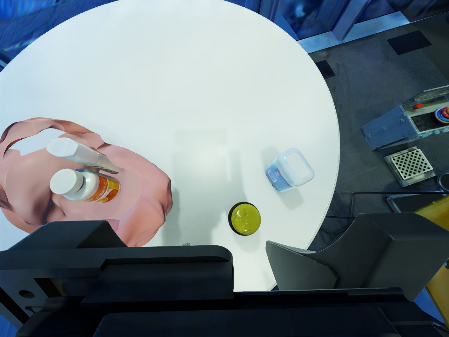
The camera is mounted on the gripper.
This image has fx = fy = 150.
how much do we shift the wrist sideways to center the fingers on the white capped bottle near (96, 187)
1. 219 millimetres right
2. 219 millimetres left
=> 2
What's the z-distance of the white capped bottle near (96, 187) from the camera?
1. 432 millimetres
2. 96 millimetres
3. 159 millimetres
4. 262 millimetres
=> 4
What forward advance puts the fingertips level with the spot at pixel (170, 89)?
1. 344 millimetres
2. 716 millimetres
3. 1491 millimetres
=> 1
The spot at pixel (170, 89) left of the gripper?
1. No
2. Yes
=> 2
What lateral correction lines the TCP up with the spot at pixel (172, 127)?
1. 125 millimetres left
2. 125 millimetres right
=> 1
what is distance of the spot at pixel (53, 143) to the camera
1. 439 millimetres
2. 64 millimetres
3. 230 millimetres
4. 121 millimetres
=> 3
